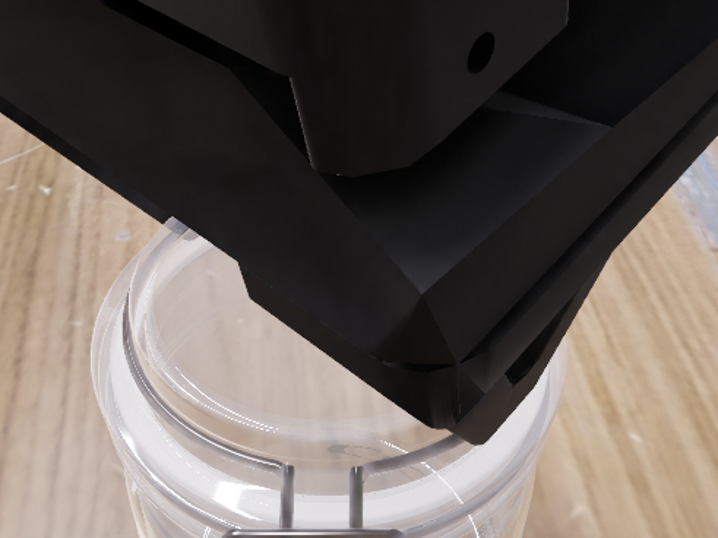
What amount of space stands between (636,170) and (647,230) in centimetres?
24.4

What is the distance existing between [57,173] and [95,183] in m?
0.016

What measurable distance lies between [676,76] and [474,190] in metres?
0.019

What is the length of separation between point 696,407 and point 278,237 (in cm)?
21.0

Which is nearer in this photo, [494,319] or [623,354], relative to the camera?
[494,319]

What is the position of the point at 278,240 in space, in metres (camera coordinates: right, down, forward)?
(-0.006, -0.002, 0.064)

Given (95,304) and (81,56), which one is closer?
(81,56)

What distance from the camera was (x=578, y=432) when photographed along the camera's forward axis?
0.241 meters

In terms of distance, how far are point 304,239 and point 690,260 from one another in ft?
0.828

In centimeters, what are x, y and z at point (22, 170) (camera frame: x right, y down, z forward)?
(-12.0, -3.5, 32.1)

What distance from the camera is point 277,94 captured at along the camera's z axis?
2.33 inches

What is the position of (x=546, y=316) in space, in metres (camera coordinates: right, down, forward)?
(0.013, 0.003, 0.067)

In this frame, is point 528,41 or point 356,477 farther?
point 356,477

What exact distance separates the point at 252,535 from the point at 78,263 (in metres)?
0.183

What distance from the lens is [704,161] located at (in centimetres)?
32.9

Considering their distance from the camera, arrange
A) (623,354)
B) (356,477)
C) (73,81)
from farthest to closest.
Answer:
(623,354) > (356,477) > (73,81)

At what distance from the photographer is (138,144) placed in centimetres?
7.2

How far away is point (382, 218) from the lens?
56mm

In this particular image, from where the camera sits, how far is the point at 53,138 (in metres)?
0.137

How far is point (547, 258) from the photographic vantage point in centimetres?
6.3

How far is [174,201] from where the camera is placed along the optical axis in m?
0.071

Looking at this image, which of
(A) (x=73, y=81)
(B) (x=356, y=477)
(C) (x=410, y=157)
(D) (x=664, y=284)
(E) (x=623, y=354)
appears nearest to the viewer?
(C) (x=410, y=157)

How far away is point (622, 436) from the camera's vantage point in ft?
0.787
